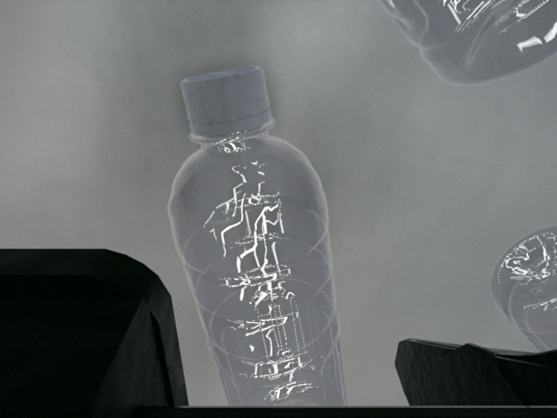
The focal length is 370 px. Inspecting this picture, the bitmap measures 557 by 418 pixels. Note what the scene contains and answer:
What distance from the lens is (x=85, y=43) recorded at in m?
0.156

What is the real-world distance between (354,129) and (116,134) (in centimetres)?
11.3

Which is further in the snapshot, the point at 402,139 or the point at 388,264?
the point at 388,264

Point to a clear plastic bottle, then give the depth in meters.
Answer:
(241,231), 0.125 meters

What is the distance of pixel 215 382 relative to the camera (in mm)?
250

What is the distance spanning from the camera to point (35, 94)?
0.164m

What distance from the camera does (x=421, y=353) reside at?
0.113 m

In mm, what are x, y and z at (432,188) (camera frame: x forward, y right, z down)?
(193, 80, -11)

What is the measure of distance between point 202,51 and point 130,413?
6.36 inches

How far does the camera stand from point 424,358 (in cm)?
11.2

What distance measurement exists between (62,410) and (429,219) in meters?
0.207

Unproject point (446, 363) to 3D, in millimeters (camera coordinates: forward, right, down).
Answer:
(96, 43, 40)

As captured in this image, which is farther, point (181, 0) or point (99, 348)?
point (181, 0)

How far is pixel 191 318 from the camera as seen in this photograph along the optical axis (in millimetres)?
224

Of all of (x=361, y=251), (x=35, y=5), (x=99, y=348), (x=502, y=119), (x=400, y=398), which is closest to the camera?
(x=99, y=348)

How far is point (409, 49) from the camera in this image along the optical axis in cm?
16.3

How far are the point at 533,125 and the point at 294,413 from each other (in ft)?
0.683

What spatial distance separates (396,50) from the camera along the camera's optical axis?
16.3cm
